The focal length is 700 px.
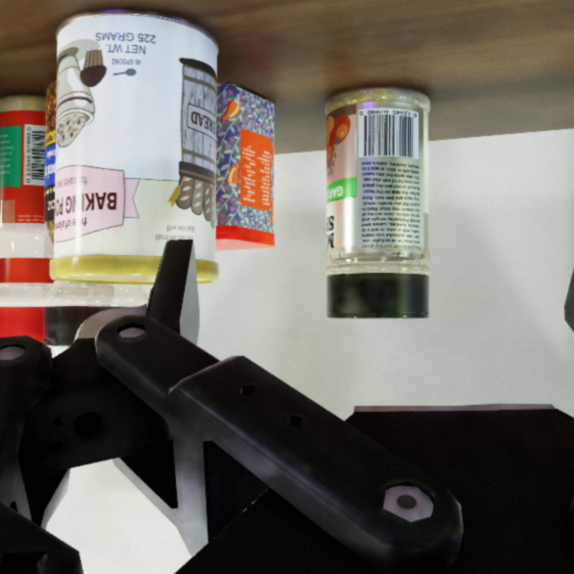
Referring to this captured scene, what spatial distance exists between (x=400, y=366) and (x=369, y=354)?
0.090ft

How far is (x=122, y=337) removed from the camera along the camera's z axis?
0.112 metres

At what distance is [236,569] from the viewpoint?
0.077 meters

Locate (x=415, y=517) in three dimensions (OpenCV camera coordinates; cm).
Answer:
(1.3, 2.4, 7.3)

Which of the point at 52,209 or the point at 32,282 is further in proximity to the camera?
the point at 32,282

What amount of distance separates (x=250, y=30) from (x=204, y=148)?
52mm

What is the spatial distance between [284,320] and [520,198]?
0.217 metres

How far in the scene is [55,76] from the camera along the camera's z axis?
1.123 feet

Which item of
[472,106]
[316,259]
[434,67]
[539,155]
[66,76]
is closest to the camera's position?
[66,76]

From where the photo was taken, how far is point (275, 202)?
610 millimetres

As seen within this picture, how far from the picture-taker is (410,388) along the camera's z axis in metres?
0.568

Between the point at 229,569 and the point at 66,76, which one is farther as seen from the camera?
the point at 66,76

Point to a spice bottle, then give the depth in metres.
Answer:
(377, 154), 0.349 metres

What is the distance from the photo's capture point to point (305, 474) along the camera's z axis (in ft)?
0.261

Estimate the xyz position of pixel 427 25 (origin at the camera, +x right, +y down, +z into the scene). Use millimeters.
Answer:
(57, -105, 282)

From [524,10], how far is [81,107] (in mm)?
173

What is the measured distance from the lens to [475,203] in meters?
0.552

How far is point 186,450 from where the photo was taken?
99 mm
